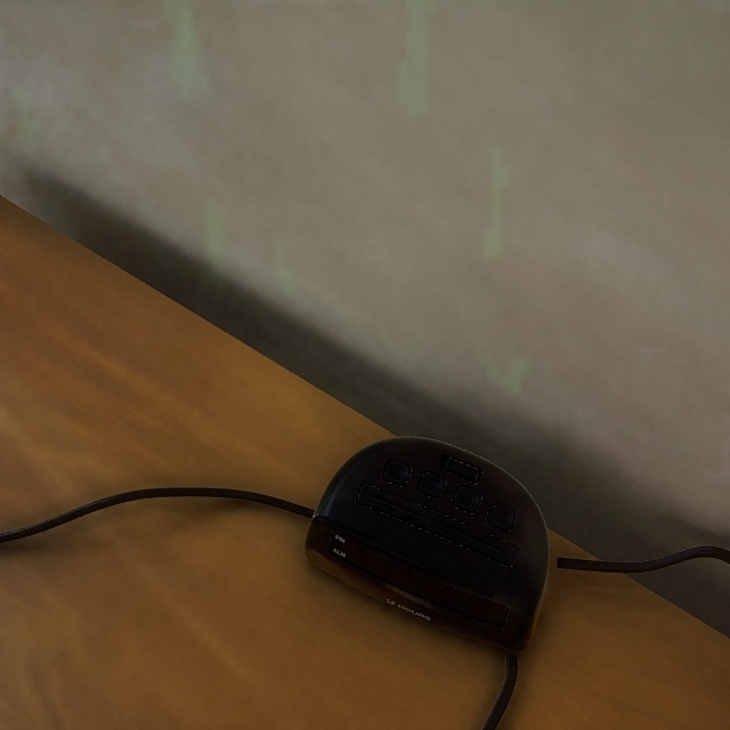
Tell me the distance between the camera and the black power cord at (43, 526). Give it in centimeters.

About 85.9 cm.

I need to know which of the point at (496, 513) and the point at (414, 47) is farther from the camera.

The point at (496, 513).

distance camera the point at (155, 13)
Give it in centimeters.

About 79.2 cm.

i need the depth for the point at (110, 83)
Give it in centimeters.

About 86.0 cm.

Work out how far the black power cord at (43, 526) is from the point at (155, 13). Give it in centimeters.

About 22.4 cm.

